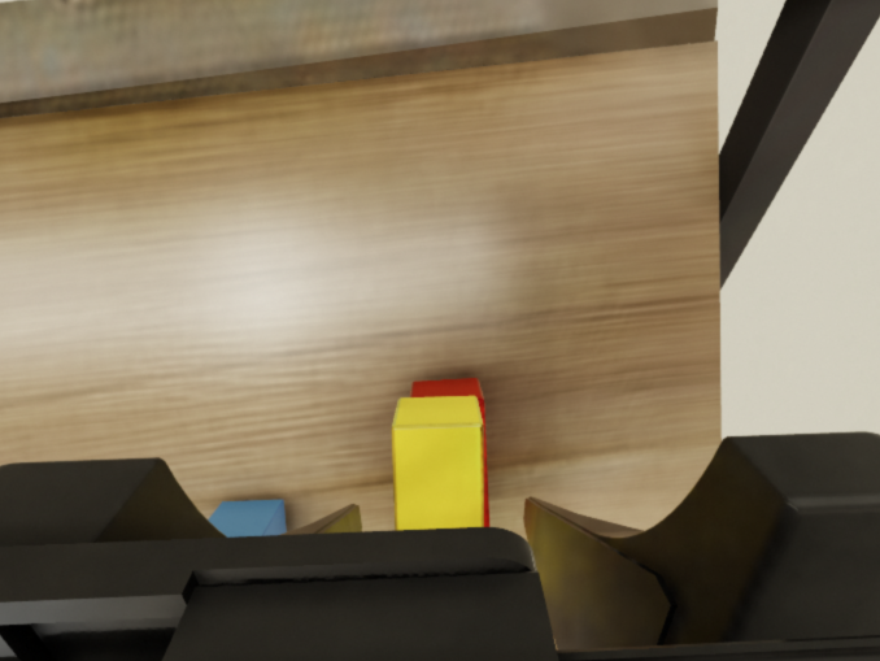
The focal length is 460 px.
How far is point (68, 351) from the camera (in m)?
0.204
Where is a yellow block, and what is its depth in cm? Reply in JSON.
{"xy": [441, 462], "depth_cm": 15.3}
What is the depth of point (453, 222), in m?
0.198
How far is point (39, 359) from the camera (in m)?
0.204
